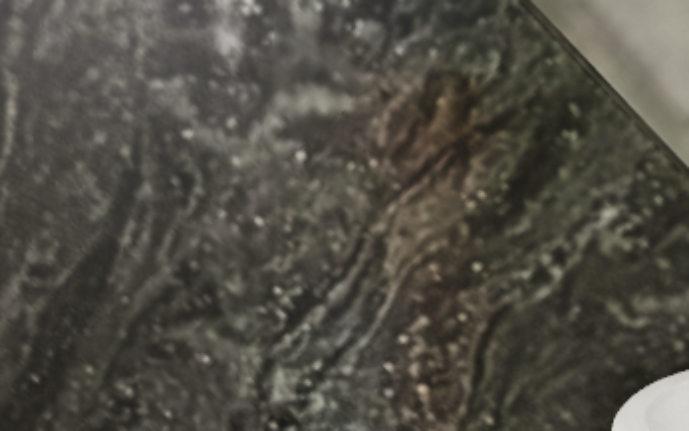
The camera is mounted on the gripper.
Estimate the camera's range to the spot at (46, 376). (Unit: meters) Digits only. 0.291
Calculate the distance from the spot at (227, 340) to the spot at (44, 424). (Unit: meters) Digits only. 0.071
From where this photo was taken, how far away is the spot at (247, 92)? (Unit: meters) Digits only. 0.260
what is distance between the spot at (141, 112) and the spot at (54, 94)
(Unit: meters) Digits only. 0.028
